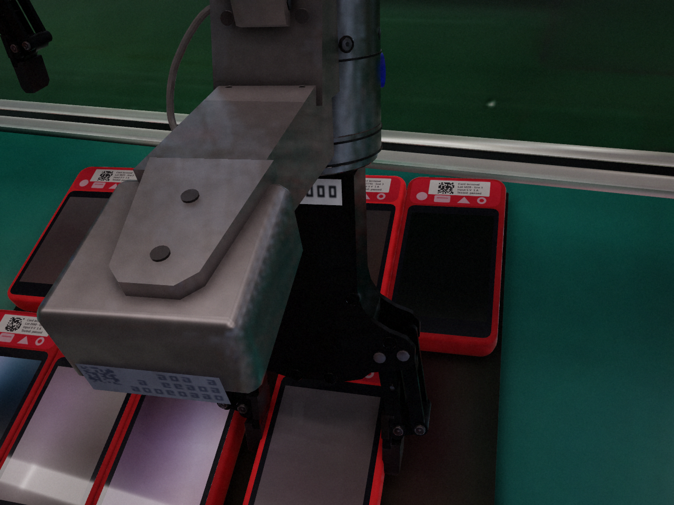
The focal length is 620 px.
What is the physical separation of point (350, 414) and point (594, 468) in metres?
0.123

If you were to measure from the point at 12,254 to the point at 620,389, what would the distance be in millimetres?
421

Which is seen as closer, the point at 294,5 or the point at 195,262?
the point at 195,262

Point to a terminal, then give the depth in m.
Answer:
[445,214], 0.383 m

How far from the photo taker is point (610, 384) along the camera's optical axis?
1.085 ft

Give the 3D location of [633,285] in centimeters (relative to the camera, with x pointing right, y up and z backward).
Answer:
(17.5, -1.9, -36.5)

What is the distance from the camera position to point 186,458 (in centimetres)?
31.2

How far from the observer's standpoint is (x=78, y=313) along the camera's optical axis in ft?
0.412

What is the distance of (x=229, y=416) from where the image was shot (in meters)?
0.323

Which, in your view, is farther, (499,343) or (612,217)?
(612,217)

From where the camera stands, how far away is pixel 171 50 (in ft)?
1.949

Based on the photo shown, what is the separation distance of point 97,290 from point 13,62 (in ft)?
1.051

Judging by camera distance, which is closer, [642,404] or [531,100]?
[642,404]

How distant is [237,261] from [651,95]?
0.426 m

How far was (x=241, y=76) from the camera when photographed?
196mm

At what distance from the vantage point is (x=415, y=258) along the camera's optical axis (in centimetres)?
36.6

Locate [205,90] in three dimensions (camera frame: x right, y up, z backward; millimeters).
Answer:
(-116, 143, -545)

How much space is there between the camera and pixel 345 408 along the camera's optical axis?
30.9cm
